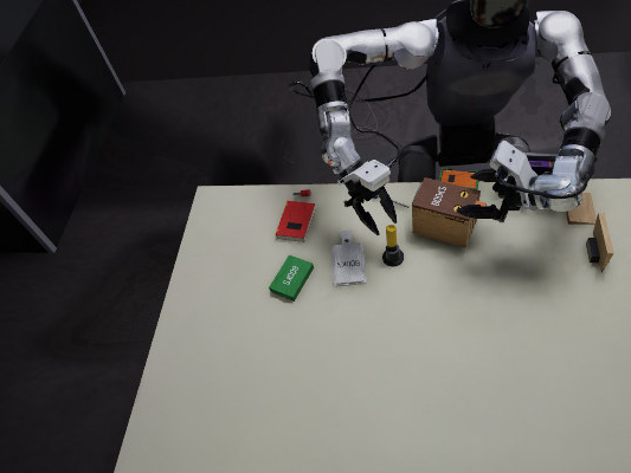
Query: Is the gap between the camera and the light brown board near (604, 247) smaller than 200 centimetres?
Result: yes
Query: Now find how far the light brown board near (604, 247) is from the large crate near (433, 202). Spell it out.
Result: thirty-two centimetres
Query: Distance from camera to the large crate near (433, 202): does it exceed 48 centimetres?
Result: yes
